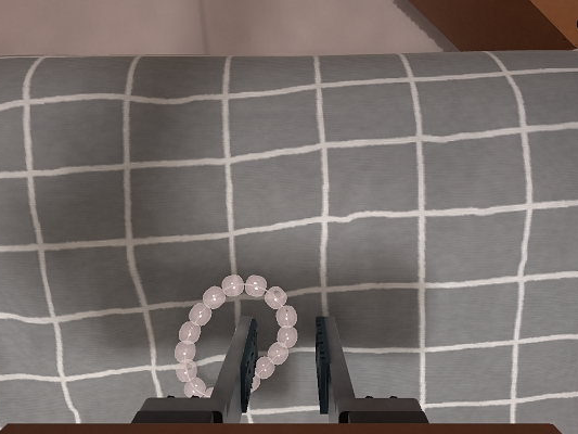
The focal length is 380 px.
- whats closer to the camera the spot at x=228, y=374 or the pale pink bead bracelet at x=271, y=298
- The spot at x=228, y=374.
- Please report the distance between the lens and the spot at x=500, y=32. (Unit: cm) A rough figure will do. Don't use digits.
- Forty-nine centimetres.
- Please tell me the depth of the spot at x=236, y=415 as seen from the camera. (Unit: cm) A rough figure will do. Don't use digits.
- Fourteen centimetres.
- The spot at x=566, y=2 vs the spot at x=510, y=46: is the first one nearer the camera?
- Yes.
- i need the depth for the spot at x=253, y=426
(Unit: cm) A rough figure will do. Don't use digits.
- Eleven centimetres.
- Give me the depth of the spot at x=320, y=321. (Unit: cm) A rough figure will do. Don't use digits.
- Nineteen centimetres.
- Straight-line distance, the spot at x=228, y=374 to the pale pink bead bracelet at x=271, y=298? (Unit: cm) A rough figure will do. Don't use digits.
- Five centimetres.
